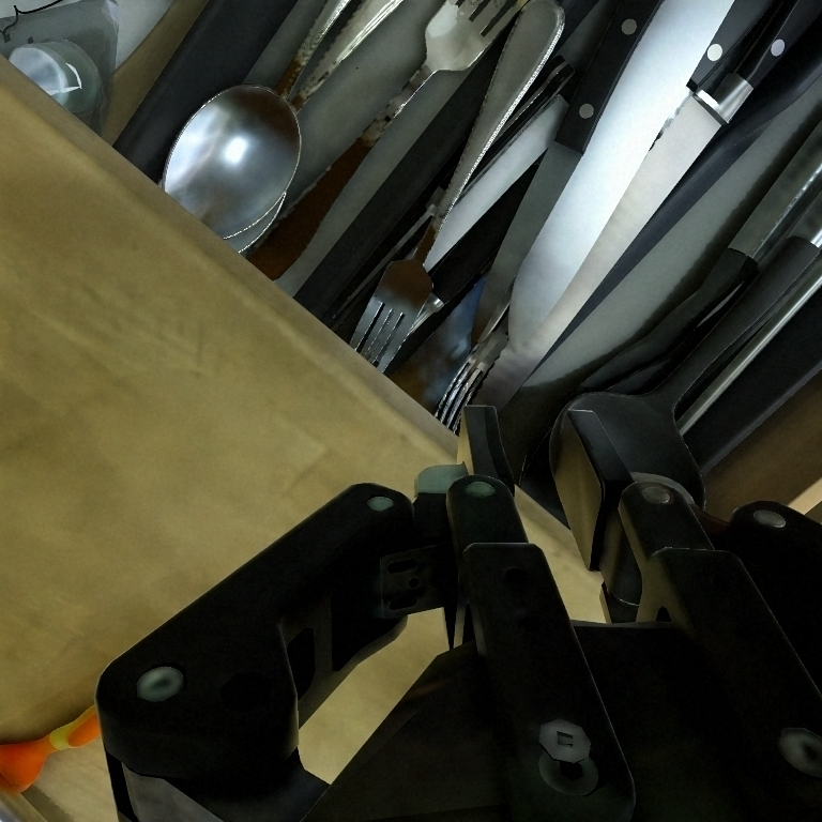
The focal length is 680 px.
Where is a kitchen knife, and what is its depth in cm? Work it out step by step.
Position in the image: (576, 127)
Edge pixels: (541, 161), (570, 176)
Size in pixels = sqrt((570 - 541)**2 + (176 - 161)**2) = 33 px
True size ~ 1.6 cm
Depth = focal length * true size / size in pixels = 680 * 1.6 / 33 = 33.0 cm
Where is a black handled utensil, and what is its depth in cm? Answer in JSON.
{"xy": [548, 82], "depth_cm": 32.5}
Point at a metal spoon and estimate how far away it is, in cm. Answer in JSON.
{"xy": [240, 122], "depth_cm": 33.3}
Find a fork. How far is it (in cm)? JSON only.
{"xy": [454, 30], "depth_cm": 32.6}
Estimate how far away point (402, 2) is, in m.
0.323
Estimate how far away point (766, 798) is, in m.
0.068
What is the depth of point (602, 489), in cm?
13.3
